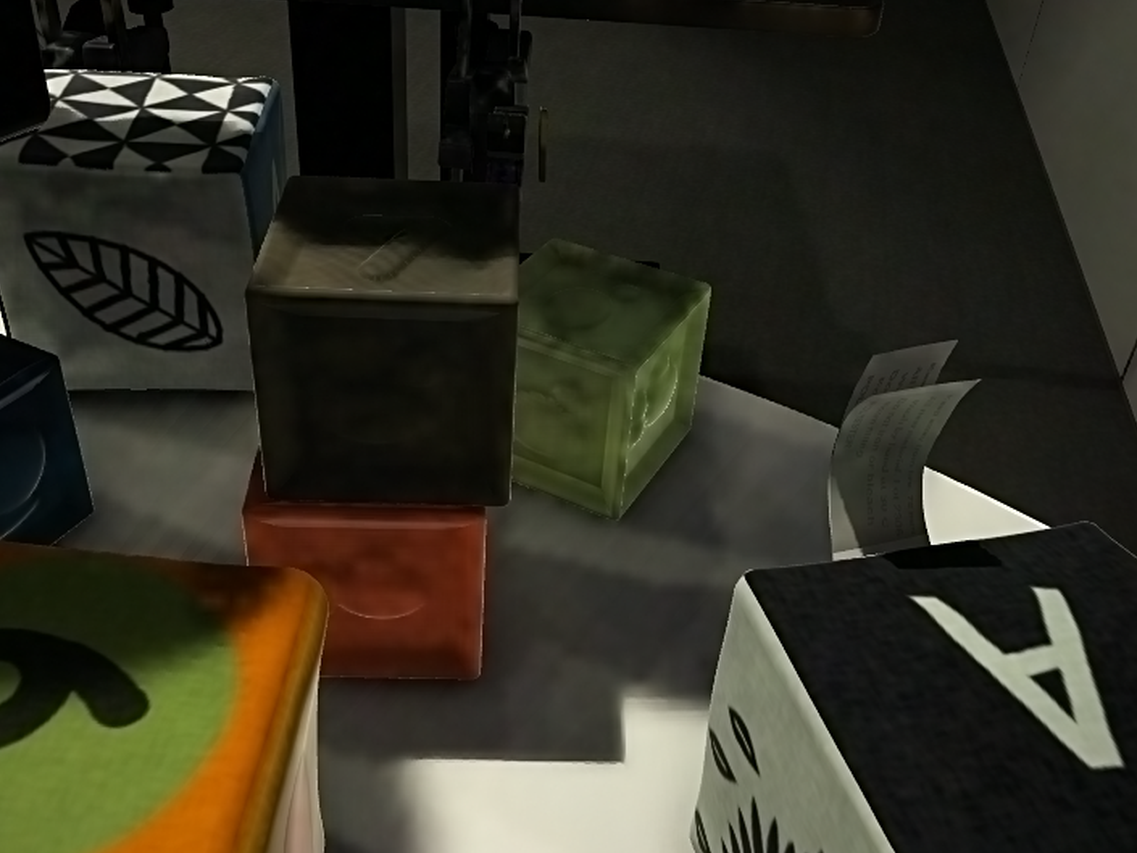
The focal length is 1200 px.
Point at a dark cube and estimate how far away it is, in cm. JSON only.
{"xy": [407, 360], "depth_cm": 24.6}
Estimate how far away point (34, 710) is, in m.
0.182
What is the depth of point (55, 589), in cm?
20.5
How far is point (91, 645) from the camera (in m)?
0.194
